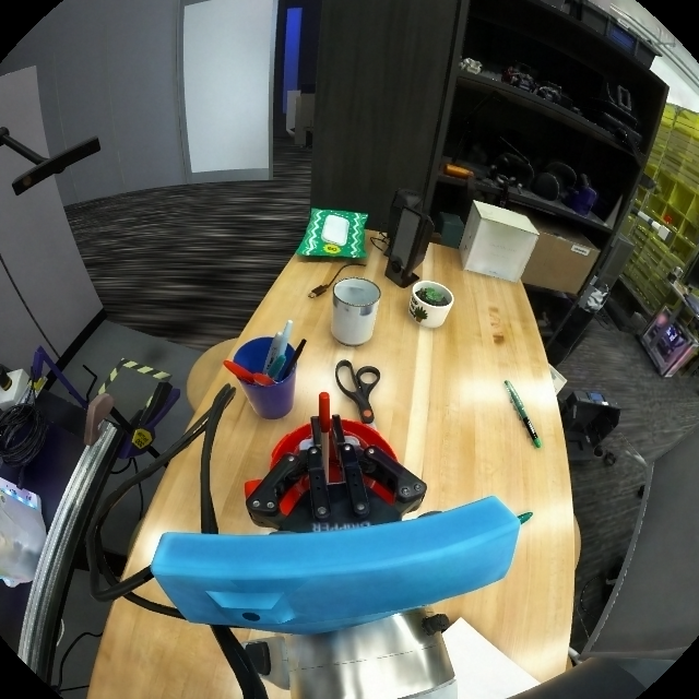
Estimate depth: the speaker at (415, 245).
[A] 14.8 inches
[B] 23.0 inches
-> B
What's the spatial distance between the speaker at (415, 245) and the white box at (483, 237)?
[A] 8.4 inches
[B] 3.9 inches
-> A
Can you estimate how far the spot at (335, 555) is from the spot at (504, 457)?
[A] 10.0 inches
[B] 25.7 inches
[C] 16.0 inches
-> C
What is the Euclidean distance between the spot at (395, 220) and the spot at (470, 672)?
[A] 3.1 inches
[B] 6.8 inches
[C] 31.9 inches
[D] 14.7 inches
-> C
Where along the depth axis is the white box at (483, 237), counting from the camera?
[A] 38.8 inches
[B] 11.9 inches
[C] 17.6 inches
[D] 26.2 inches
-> D
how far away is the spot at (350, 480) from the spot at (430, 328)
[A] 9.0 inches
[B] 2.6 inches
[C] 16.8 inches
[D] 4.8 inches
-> C
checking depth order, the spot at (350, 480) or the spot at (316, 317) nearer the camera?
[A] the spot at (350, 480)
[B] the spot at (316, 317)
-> A
